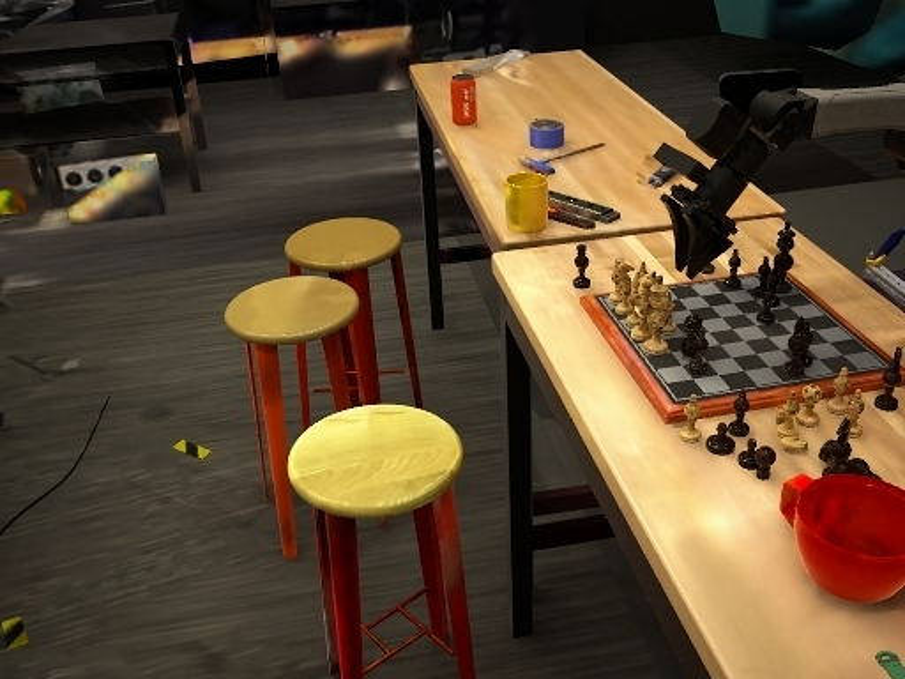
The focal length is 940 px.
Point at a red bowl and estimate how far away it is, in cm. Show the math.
Position in the image: (863, 517)
Opposite edges: (842, 473), (842, 599)
Span in pixels = 599 − 473 = 126 px
Actual span ≈ 14.2 cm
Distance from the camera = focal length × actual span / span in pixels = 940 × 14.2 / 126 = 105.9 cm
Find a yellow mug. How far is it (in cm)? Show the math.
Position in the image: (525, 195)
Opposite edges: (505, 202), (547, 202)
Span in pixels = 547 − 505 = 42 px
Actual span ≈ 8.3 cm
Distance from the camera = focal length × actual span / span in pixels = 940 × 8.3 / 42 = 185.8 cm
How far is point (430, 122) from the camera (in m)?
2.885
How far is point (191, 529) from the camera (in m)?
2.669
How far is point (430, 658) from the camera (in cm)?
222.4
